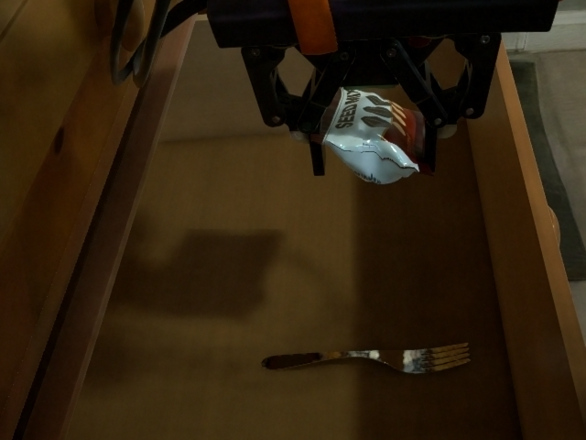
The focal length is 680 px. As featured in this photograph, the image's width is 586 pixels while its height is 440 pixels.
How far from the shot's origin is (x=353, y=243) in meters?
0.641

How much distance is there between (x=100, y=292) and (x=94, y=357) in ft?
0.782

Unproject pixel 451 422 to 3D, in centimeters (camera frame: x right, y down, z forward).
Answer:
(11.9, 15.1, 50.6)

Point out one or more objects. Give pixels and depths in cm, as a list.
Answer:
- metal fork [398, 357]: 54.4 cm

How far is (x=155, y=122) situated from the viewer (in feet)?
1.573

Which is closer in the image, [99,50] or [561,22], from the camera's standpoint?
[99,50]

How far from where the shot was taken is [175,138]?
2.573 feet

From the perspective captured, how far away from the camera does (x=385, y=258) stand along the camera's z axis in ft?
2.045

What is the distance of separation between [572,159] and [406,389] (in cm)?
87.8

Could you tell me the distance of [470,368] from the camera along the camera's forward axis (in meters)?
0.535

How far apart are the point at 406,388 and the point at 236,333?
0.503 ft

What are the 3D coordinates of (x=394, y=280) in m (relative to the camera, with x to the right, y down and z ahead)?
(0.090, 0.054, 0.604)

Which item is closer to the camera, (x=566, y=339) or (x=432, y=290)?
(x=566, y=339)

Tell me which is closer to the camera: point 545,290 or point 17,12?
point 17,12

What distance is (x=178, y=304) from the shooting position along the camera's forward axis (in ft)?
2.032

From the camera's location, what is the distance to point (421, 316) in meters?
0.574

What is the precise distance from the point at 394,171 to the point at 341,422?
0.692ft

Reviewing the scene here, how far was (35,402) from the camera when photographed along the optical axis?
33.3cm
